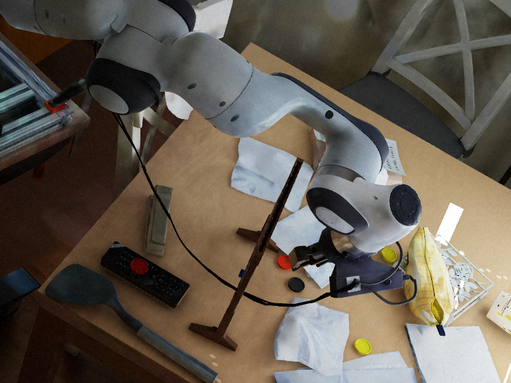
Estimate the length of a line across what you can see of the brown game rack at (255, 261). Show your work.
True span ≈ 35.9 cm
Edge pixels: (211, 340), (299, 158)
Span in pixels = sqrt((299 - 211)^2 + (340 - 158)^2) = 202 px
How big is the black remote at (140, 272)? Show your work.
True span ≈ 16.1 cm
Edge pixels: (106, 252), (182, 297)
Span in pixels = sqrt((182 - 106)^2 + (297 - 252)^2) = 88 px
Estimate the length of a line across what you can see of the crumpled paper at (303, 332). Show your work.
True span ≈ 13.2 cm
Edge pixels: (279, 325), (344, 346)
Span in pixels = sqrt((344 - 279)^2 + (346 - 325)^2) = 68 px
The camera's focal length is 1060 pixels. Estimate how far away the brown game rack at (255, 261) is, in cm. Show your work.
Distance = focal length * true span / span in pixels = 1060 * 35.9 / 202 = 188.4 cm
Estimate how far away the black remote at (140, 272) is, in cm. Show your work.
Distance = focal length * true span / span in pixels = 1060 * 16.1 / 88 = 193.9 cm
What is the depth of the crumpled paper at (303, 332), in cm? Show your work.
Distance = focal length * true span / span in pixels = 1060 * 13.2 / 68 = 205.8 cm
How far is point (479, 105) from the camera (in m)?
3.11
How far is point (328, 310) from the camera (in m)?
2.00
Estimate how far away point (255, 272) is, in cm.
201.6
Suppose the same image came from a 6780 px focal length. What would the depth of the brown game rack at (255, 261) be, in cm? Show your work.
Distance = focal length * true span / span in pixels = 6780 * 35.9 / 202 = 1205.0 cm
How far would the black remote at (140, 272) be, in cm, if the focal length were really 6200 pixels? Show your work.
Distance = focal length * true span / span in pixels = 6200 * 16.1 / 88 = 1134.3 cm
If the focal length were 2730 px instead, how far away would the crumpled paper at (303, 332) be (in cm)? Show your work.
Distance = focal length * true span / span in pixels = 2730 * 13.2 / 68 = 529.9 cm
